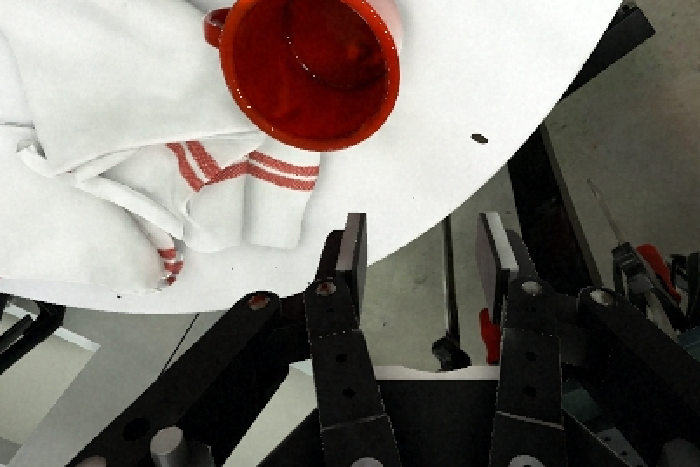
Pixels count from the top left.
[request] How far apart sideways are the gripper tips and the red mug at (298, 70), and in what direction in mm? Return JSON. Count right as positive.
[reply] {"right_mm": -77}
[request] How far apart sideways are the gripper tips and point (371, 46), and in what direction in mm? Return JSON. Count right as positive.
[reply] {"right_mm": -27}
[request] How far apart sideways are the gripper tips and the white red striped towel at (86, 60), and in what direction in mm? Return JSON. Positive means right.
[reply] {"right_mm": -223}
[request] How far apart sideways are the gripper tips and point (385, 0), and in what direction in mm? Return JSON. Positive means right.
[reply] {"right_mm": -17}
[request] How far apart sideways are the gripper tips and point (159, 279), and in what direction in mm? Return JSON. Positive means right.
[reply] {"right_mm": -217}
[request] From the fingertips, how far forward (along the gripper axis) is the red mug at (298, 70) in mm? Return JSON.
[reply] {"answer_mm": 157}
